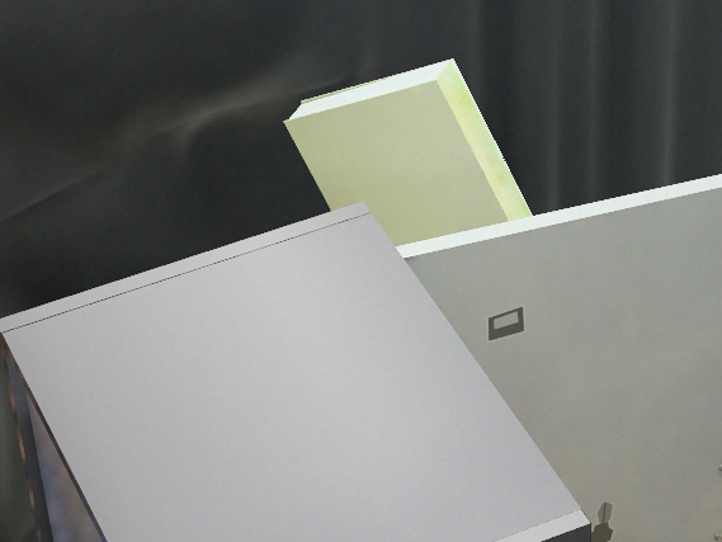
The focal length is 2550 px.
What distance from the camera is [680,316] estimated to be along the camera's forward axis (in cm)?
221.4

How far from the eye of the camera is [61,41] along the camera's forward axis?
115.45 inches

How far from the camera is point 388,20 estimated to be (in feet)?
10.47

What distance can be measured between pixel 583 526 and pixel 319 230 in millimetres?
383

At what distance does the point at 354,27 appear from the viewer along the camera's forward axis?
3.14m

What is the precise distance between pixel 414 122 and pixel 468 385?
45.3 cm

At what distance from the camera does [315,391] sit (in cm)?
192.1

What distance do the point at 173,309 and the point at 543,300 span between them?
340mm

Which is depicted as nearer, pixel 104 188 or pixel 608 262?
pixel 608 262

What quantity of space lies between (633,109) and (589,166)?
104 millimetres

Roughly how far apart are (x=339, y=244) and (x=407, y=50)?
1.23 metres

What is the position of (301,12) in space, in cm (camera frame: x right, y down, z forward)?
(-7.2, -31.2, 307.5)

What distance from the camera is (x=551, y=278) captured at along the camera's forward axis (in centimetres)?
214.2

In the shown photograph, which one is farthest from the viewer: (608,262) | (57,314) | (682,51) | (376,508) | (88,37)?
(682,51)

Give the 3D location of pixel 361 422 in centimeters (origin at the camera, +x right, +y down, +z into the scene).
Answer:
(0.0, 11.2, 189.4)

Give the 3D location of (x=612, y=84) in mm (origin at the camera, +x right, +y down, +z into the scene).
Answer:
(342, -254, 3468)

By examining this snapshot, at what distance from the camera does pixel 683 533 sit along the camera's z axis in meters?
2.40

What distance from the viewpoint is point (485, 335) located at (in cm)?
216.3

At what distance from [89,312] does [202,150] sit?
127.6cm

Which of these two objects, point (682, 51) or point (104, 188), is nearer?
point (104, 188)

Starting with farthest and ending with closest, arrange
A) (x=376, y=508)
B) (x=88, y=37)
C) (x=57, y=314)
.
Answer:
(x=88, y=37) → (x=57, y=314) → (x=376, y=508)

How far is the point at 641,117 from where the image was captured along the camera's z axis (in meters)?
3.50

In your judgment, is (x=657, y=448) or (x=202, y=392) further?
(x=657, y=448)
